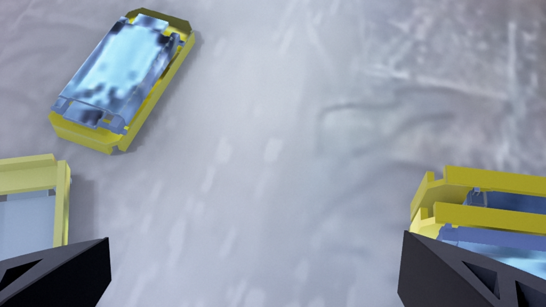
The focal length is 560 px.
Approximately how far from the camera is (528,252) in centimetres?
14.3

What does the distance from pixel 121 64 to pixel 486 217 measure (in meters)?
0.13

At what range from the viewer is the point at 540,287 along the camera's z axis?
0.09 metres

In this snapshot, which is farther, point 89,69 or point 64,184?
point 89,69

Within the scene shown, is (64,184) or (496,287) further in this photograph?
(64,184)

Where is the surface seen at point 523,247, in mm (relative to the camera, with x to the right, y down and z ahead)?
(64, 24, 144)

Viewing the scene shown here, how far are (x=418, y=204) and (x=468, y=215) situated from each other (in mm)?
19

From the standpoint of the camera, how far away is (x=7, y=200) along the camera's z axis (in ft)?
0.57

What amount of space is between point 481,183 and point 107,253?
0.10 metres

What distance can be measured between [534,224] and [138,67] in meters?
0.13

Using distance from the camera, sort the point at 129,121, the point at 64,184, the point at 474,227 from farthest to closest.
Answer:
the point at 129,121
the point at 64,184
the point at 474,227

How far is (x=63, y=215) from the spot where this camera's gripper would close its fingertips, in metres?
0.07

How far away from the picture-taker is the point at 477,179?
0.15 metres

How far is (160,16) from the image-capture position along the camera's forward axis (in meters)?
0.21

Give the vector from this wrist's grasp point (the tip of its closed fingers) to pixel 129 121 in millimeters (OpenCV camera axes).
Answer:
(-44, -34, 64)

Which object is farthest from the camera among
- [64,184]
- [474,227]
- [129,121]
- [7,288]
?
[129,121]

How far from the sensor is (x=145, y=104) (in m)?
0.19

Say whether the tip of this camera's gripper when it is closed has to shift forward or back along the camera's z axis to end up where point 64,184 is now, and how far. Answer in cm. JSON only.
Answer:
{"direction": "forward", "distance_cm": 4.4}

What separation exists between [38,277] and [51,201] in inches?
3.34

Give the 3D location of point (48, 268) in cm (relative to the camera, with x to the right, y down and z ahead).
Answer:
(-4.0, 2.1, 10.0)

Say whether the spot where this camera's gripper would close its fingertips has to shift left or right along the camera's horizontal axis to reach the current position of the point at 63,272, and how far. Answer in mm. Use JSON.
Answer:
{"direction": "left", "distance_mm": 34}

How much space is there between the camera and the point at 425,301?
11.1cm

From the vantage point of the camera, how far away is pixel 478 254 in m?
0.11

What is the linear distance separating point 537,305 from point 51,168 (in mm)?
140

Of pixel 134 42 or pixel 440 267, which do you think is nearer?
pixel 440 267

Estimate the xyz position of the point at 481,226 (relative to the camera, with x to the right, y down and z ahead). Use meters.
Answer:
(0.054, 0.019, 0.145)

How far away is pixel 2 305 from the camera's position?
0.08 meters
